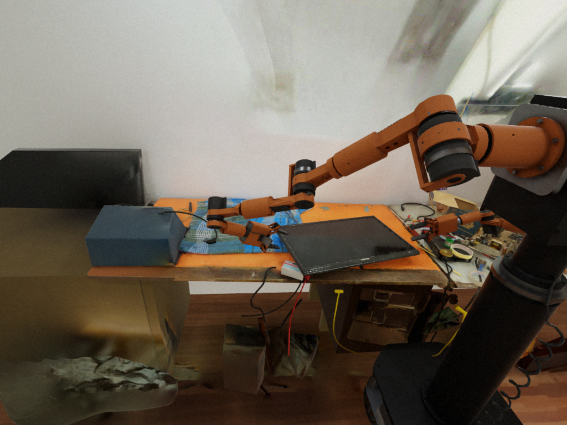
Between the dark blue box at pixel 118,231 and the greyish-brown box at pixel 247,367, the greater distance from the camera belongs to the greyish-brown box.
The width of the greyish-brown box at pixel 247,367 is 20.9 cm.
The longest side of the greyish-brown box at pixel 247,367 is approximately 32.6 cm.
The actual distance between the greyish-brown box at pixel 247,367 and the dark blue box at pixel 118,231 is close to 83.0 cm.
